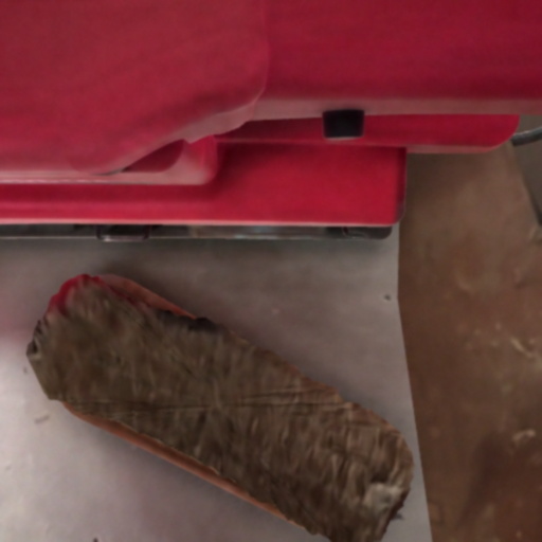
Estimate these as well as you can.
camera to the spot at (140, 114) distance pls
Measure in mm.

Depth: 88 mm.

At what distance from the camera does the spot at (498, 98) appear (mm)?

Estimated at 96 mm.

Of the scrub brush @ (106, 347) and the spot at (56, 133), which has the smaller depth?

The spot at (56, 133), I think.

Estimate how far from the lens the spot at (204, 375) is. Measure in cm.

It's roughly 18.3 cm from the lens.

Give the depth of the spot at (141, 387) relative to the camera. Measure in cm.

18.3 cm or so.

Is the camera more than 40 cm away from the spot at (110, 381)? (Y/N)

N.

